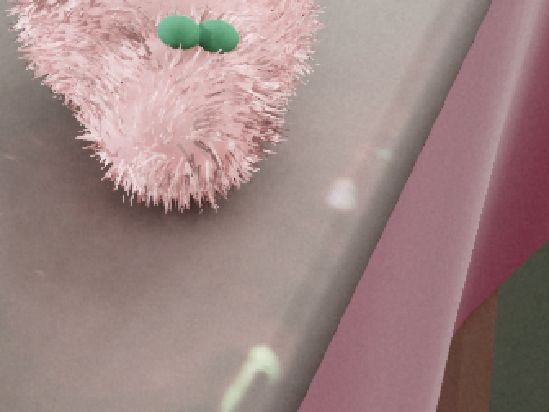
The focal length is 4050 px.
Find the real distance, not the image one, between pixel (x=482, y=236) and pixel (x=481, y=187). Report lengths in millimetres.
approximately 111 millimetres

In this image, which is closer: pixel (x=487, y=304) or pixel (x=481, y=187)?
pixel (x=481, y=187)

how far away is pixel (x=111, y=146) from the camera in this shot
Report lengths in millimetres.
approximately 563 millimetres

Please determine whether pixel (x=409, y=326) is closer to the camera than pixel (x=164, y=77). Yes or no?
no

Which one is closer to the lens, pixel (x=482, y=236) or pixel (x=275, y=100), in this image?
pixel (x=275, y=100)

